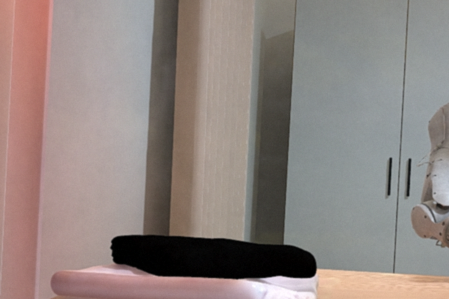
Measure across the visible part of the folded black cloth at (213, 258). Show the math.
True span ≈ 27.9 cm
Opposite edges: (111, 253), (316, 263)
Span in pixels = √((316 - 111)² + (263 - 253)²) = 205 px
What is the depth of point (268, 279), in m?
0.960
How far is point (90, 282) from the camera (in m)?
0.670
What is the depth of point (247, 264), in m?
0.730
